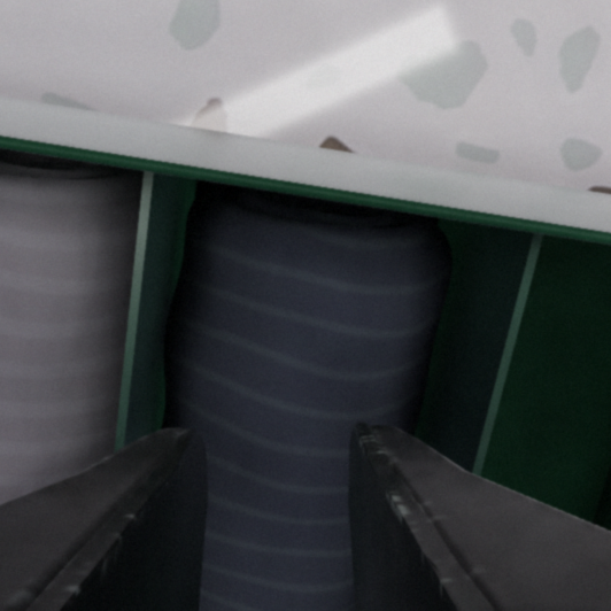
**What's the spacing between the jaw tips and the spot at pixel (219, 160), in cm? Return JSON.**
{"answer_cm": 5.8}

